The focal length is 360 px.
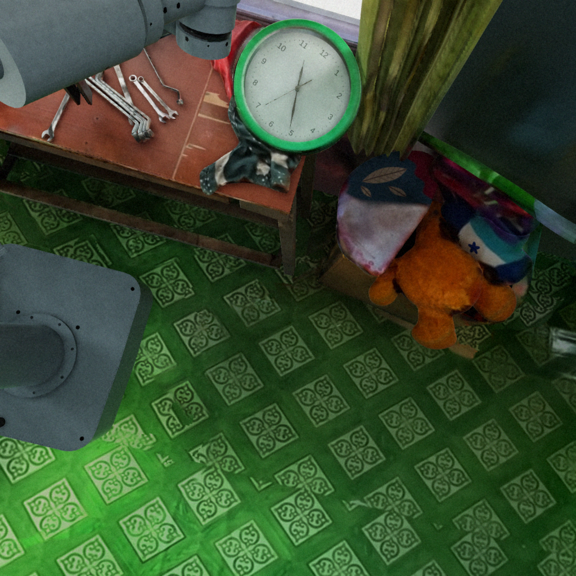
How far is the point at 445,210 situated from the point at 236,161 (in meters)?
0.602

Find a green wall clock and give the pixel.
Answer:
[288,85]

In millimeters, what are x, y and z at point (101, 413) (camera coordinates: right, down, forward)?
(-564, 380, 1092)

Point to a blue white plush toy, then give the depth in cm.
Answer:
(490, 247), 99.0 cm

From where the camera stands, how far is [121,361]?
3.703ft

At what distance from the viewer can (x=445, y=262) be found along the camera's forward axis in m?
0.981

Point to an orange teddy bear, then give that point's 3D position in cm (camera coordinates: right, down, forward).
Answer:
[428, 272], at (38.4, -4.2, 98.9)

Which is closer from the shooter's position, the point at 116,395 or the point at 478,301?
the point at 478,301

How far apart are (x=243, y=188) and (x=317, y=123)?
0.730 feet

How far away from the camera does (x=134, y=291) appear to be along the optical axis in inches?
45.65

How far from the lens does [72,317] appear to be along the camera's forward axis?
113.1 cm

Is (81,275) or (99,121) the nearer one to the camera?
(99,121)

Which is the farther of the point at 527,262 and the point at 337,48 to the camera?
the point at 527,262

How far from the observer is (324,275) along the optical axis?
140.9cm

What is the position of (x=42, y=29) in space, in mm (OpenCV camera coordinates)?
(-167, -176, 245)

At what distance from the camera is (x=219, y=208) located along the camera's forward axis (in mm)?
1348

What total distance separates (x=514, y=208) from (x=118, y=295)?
3.888 feet

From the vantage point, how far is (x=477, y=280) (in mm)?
993

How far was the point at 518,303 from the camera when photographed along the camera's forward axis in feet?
3.491

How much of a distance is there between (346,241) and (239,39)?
1.766ft
